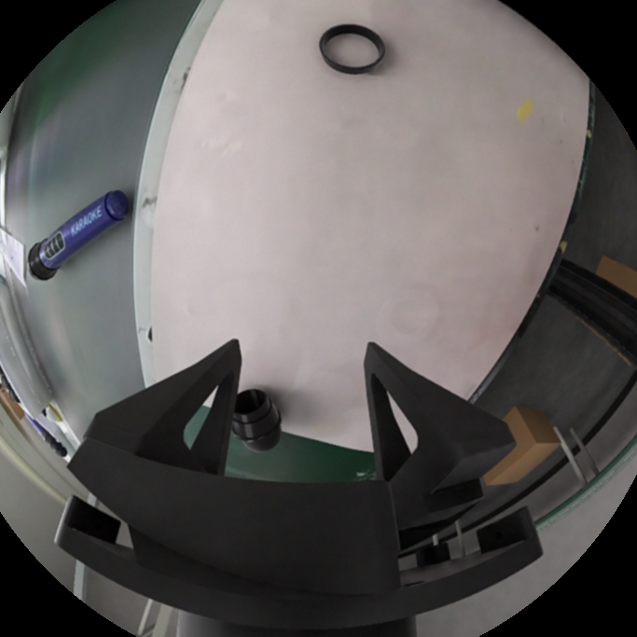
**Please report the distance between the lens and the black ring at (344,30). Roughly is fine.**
About 9 cm from the camera.

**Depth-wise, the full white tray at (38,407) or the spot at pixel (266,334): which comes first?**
The closer one is the spot at pixel (266,334).

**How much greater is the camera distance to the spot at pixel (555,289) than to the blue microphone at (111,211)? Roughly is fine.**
That's about 26 cm.

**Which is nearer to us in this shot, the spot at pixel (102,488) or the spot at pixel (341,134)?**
It looks like the spot at pixel (102,488) is nearer.

